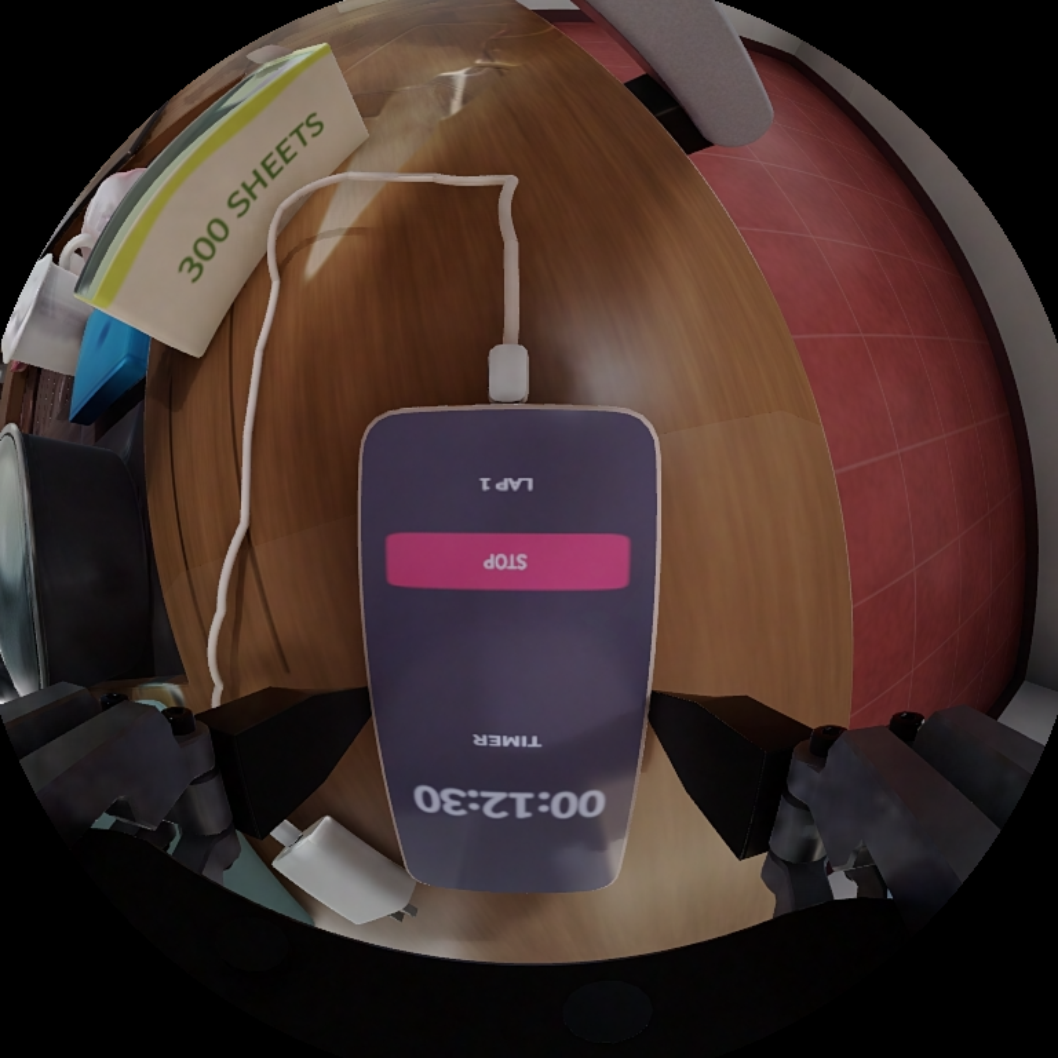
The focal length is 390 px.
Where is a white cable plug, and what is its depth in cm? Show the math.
Position in the image: (514, 360)
Edge pixels: (487, 374), (528, 374)
Apparent span = 528 - 487 = 41 px
Real span ≈ 1.0 cm
Distance from the camera = focal length · real span / apparent span = 390 · 1.0 / 41 = 9.5 cm
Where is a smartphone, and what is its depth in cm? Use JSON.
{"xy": [470, 558], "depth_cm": 8.9}
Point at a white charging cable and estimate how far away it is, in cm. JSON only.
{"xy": [507, 179], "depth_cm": 9.0}
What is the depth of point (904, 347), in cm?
81.3
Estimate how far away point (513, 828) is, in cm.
9.2
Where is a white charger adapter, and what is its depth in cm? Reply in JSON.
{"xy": [362, 869], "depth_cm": 11.1}
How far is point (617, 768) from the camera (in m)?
0.091
